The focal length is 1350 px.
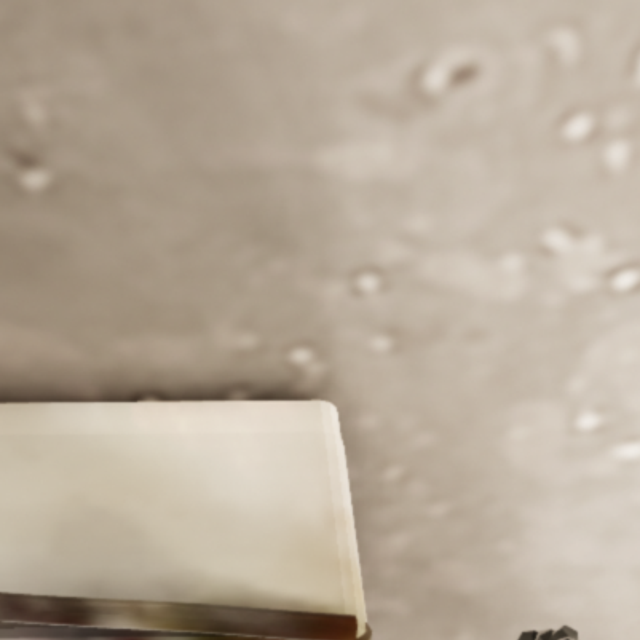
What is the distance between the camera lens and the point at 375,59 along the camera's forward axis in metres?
0.07

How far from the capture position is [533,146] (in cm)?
7.2

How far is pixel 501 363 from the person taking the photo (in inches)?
3.17

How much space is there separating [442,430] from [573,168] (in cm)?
1.9

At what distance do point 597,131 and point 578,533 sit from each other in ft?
0.10

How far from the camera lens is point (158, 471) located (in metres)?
0.07

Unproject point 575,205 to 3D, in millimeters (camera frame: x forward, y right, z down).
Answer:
(74, 14, -6)

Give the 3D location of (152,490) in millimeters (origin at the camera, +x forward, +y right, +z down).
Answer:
(72, -9, 9)

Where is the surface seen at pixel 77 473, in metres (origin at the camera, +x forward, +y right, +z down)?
(0.073, -0.013, 0.008)

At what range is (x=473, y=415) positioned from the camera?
0.08 m

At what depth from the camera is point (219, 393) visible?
0.08m

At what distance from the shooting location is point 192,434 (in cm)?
7.6

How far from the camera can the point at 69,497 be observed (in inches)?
2.82

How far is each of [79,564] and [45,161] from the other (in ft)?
0.07

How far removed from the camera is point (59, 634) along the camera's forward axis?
2.53 inches
